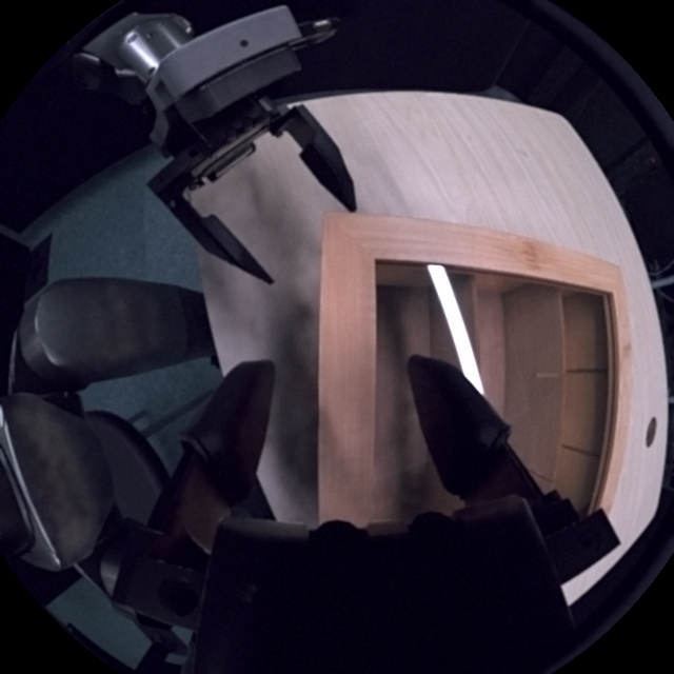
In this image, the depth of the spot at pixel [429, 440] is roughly 8 cm.
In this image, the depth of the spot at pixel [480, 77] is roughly 74 cm.
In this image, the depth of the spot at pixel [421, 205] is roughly 22 cm.
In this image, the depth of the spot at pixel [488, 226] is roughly 22 cm.
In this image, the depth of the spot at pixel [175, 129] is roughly 9 cm.
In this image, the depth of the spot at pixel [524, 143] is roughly 24 cm.
